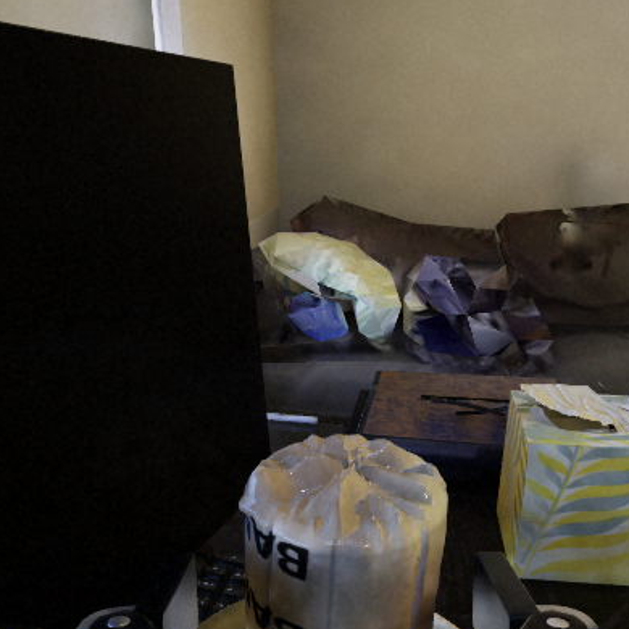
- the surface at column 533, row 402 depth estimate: 60.6 centimetres.
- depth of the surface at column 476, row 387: 86.4 centimetres.
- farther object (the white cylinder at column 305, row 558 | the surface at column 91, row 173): The surface at column 91, row 173.
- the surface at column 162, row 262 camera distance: 42.1 centimetres.
